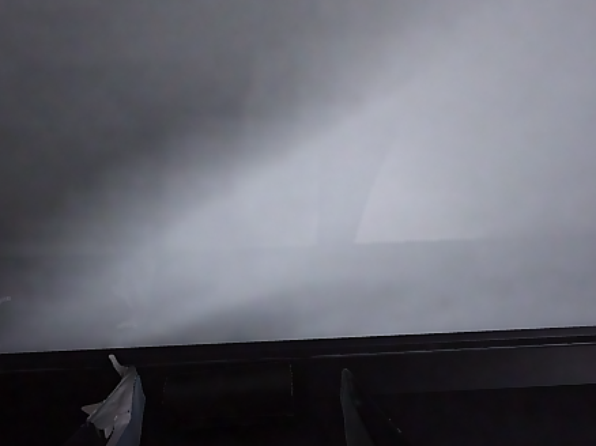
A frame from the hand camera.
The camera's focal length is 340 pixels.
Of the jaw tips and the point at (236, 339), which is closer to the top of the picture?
The point at (236, 339) is nearer the top of the picture than the jaw tips.

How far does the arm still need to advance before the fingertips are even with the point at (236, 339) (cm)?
Roughly 1cm ahead of the tips.

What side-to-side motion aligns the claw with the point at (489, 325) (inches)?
Best guess: 3in to the right.

